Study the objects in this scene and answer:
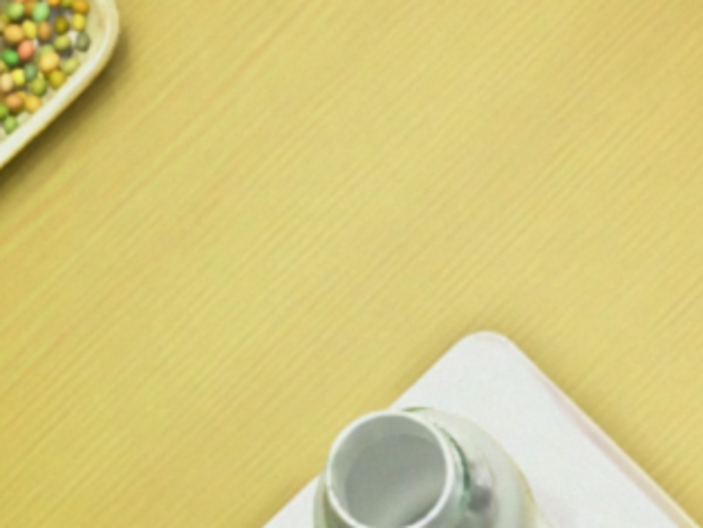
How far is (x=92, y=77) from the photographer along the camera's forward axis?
117.1 centimetres

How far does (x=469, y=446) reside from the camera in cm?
96.0

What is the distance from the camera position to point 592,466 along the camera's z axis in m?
1.11

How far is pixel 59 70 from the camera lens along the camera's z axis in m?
1.18

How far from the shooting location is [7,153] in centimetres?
116.5

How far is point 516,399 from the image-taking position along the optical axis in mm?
1126
